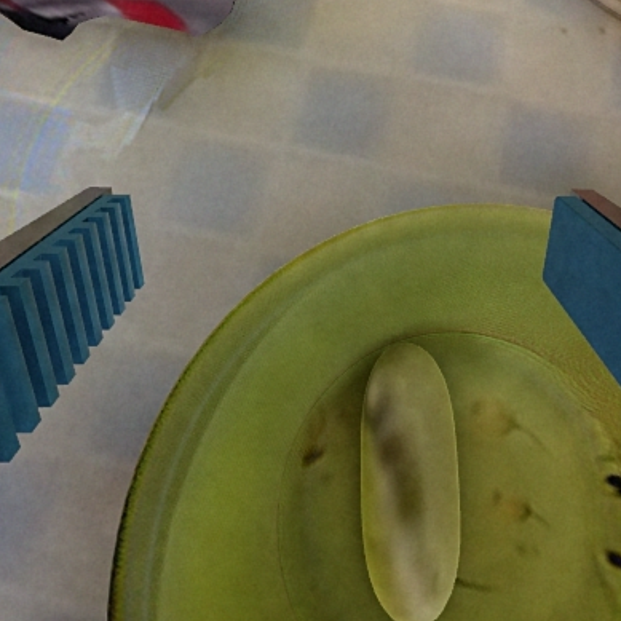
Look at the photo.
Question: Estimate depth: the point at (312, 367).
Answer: From where the picture was taken, the point at (312, 367) is about 29.0 cm away.

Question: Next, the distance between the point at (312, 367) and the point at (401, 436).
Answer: The actual distance between the point at (312, 367) and the point at (401, 436) is close to 5.9 cm.

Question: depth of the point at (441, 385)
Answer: Along the camera's viewing axis, the point at (441, 385) is 29.8 cm out.

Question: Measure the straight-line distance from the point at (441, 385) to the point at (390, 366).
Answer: distance from the point at (441, 385) to the point at (390, 366) is roughly 3.1 cm

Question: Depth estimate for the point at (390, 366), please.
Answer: The point at (390, 366) has a depth from the camera of 29.8 cm.

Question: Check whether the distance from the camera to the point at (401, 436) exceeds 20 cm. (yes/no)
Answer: Yes.

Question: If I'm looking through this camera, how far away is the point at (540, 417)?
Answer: The distance from the camera to the point at (540, 417) is 32.7 cm.

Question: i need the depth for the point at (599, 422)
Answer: The estimated depth of the point at (599, 422) from the camera is 31.0 cm.

